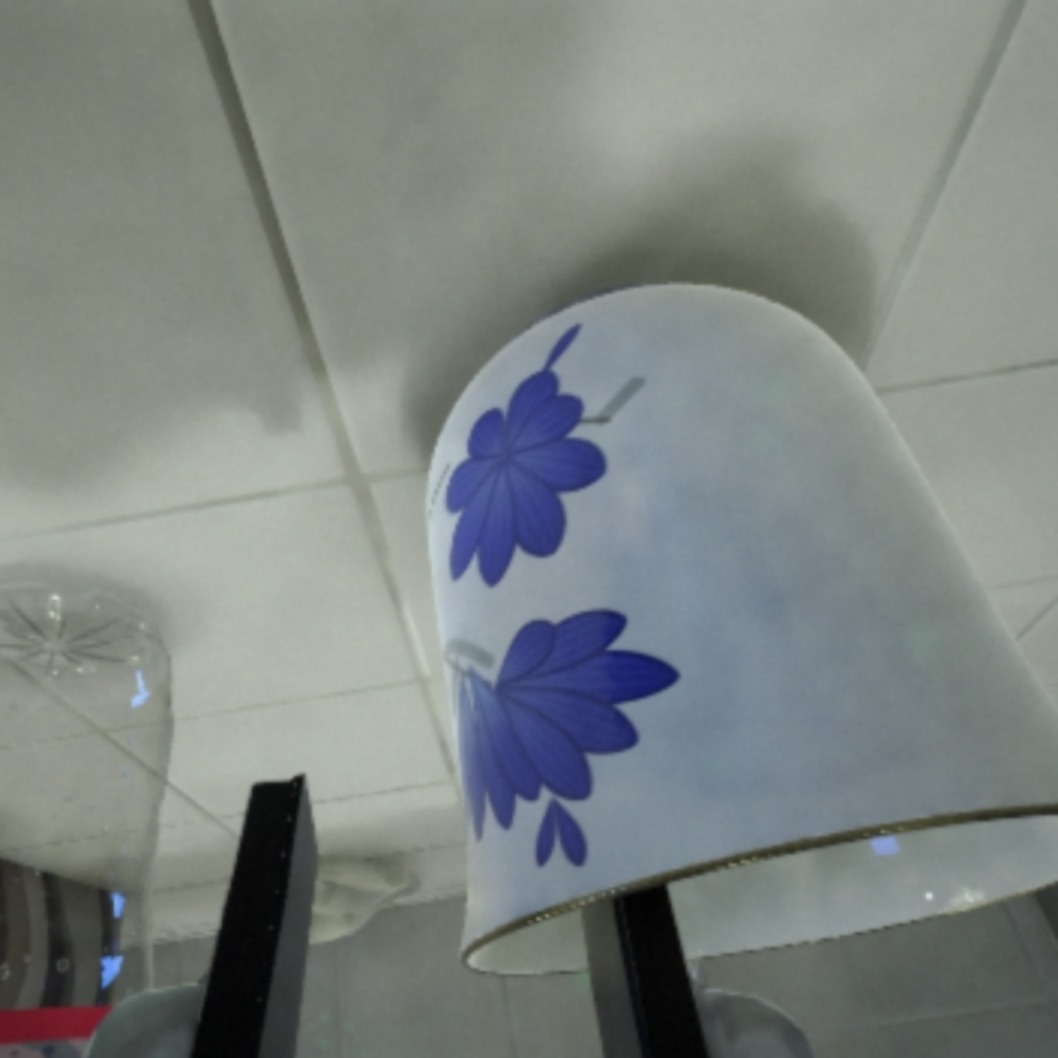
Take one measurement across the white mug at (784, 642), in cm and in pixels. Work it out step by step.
True size ≈ 11.4 cm
Endpoints: (747, 293), (817, 940)
Size in the image = sqrt((817 - 747)^2 + (940 - 293)^2) = 651 px
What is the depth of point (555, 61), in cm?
11.5
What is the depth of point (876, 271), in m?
0.15
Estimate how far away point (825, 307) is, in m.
0.16
